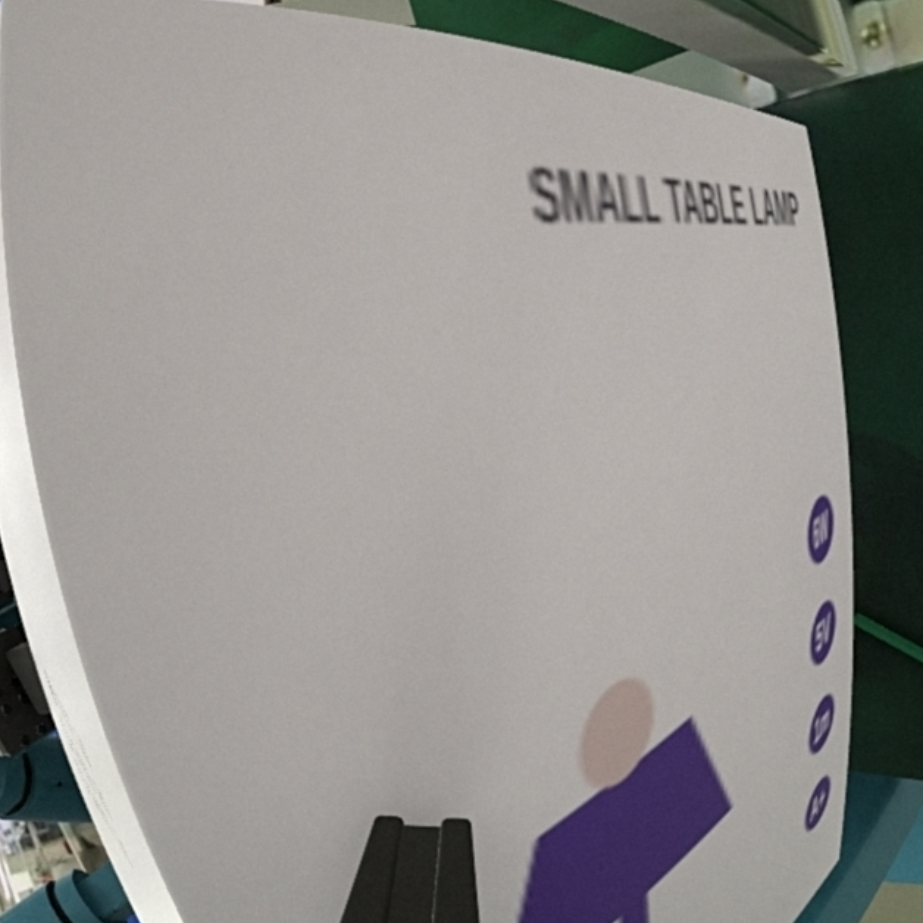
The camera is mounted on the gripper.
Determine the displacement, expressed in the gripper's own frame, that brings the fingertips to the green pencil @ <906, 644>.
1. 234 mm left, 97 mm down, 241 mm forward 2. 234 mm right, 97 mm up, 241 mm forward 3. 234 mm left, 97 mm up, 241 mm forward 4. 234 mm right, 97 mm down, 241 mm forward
4
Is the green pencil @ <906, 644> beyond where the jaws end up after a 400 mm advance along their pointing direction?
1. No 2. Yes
1
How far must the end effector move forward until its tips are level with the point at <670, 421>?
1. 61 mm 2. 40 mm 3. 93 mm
1
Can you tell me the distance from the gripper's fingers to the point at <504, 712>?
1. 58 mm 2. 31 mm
2
